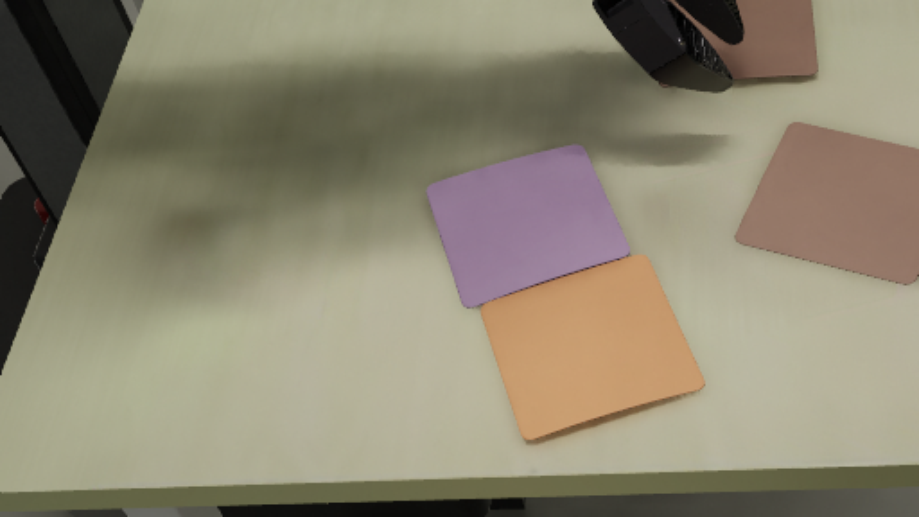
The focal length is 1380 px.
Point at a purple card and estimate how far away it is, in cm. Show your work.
Location: (487, 254)
Opposite edges: (443, 248), (606, 194)
Size in pixels = √((606 - 443)² + (248 - 194)²) = 172 px
Physical size ≈ 10.0 cm
Depth = focal length · physical size / size in pixels = 1380 · 10.0 / 172 = 80.2 cm
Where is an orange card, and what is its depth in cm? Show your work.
Location: (629, 359)
Opposite edges: (501, 376), (676, 318)
Size in pixels = √((676 - 501)² + (376 - 318)²) = 184 px
Physical size ≈ 9.9 cm
Depth = focal length · physical size / size in pixels = 1380 · 9.9 / 184 = 74.2 cm
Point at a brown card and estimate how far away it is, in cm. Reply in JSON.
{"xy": [831, 218], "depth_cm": 75.8}
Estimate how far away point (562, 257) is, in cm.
77.4
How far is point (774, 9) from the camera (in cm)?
88.0
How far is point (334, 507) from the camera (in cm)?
126.7
